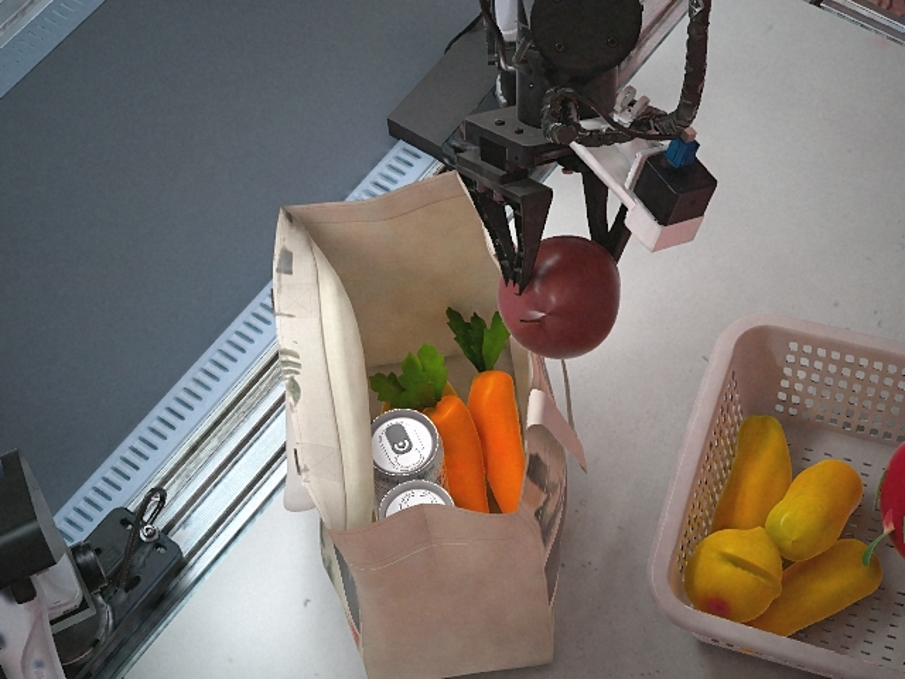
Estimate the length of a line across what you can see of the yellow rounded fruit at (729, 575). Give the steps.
Physical size ≈ 6.9 cm
Endpoints: (683, 580), (781, 571)
Size in the image = √((781 - 683)² + (580 - 571)²) = 98 px
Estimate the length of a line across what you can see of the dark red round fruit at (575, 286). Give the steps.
Physical size ≈ 7.6 cm
Endpoints: (517, 341), (610, 254)
Size in the image = √((610 - 517)² + (341 - 254)²) = 127 px
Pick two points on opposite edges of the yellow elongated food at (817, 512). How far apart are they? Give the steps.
Physical size ≈ 4.8 cm
Endpoints: (787, 490), (842, 530)
Size in the image = √((842 - 787)² + (530 - 490)²) = 68 px
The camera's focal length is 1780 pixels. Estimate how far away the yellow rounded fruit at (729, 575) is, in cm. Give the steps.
Distance = focal length × physical size / size in the image = 1780 × 6.9 / 98 = 125.3 cm
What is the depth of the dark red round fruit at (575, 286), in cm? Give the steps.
Distance = focal length × physical size / size in the image = 1780 × 7.6 / 127 = 106.5 cm
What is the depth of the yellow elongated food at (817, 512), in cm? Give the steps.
Distance = focal length × physical size / size in the image = 1780 × 4.8 / 68 = 125.6 cm
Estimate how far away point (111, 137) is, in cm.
160.1
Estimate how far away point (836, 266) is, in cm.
147.4
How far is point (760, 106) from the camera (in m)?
1.567
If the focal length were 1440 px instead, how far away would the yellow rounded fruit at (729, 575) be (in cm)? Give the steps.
Distance = focal length × physical size / size in the image = 1440 × 6.9 / 98 = 101.4 cm
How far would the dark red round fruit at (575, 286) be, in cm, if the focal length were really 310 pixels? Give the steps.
Distance = focal length × physical size / size in the image = 310 × 7.6 / 127 = 18.6 cm
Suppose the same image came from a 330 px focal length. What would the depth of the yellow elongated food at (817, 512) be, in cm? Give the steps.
Distance = focal length × physical size / size in the image = 330 × 4.8 / 68 = 23.3 cm
